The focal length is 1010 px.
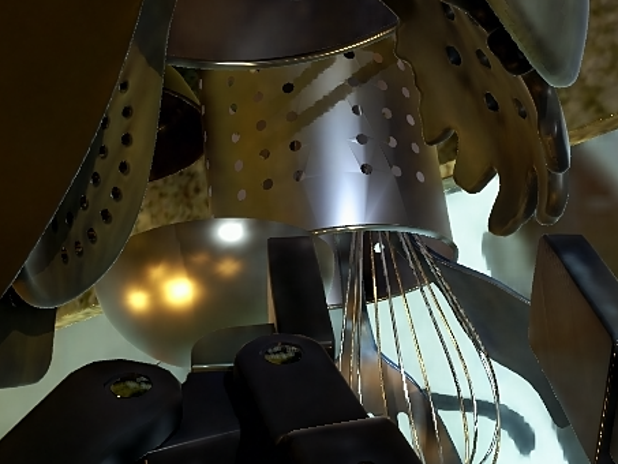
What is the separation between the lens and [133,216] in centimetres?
28.6

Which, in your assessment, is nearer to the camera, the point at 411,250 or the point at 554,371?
the point at 554,371

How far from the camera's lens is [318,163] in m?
0.46

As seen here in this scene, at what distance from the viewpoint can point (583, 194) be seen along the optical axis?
577mm

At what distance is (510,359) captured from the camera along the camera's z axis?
0.52 meters

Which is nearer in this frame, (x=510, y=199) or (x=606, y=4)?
(x=510, y=199)

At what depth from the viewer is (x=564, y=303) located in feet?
0.51

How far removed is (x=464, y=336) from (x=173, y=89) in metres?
0.23

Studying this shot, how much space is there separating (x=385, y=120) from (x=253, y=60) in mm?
176

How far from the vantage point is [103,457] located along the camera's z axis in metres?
0.10

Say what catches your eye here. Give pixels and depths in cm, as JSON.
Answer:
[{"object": "wire whisk", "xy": [498, 407], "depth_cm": 45.3}, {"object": "ladle", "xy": [553, 17], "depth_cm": 19.1}]

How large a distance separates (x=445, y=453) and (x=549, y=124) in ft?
1.17

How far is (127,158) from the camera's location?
11.11 inches

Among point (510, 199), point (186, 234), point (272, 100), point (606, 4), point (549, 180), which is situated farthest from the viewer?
point (606, 4)

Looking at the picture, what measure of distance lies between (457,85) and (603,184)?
31.5cm

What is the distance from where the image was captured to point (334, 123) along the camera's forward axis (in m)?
0.46

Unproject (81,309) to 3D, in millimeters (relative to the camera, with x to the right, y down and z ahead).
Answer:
(-169, 57, 758)

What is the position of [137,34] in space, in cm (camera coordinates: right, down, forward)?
(-4.6, -5.3, 27.1)
